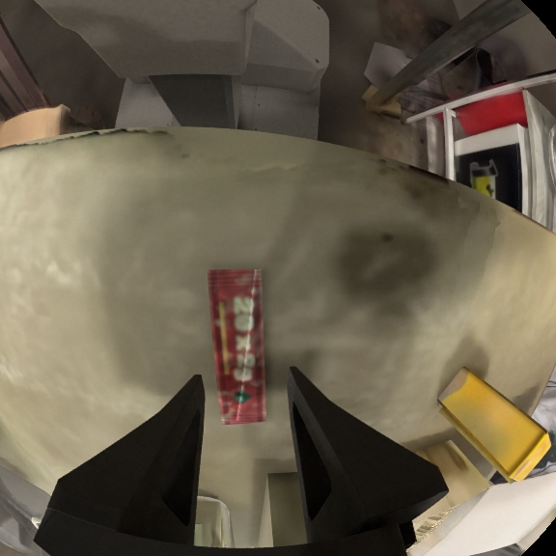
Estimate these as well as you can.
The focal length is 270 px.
- the red coffee stick packet at pixel (227, 310) approach depth from fingertips: 0.9 inches
- pixel (166, 95) offset from gripper (L/R): 4.8 inches to the left
- pixel (223, 105) approach depth from fingertips: 14.8 inches
- Vertical gripper aim correction toward the red coffee stick packet at pixel (227, 310) (wrist cam): up
- end effector line-up move for pixel (223, 105): 1.4 inches to the left, then 7.7 inches up
- pixel (165, 47) range from camera: 7.5 inches
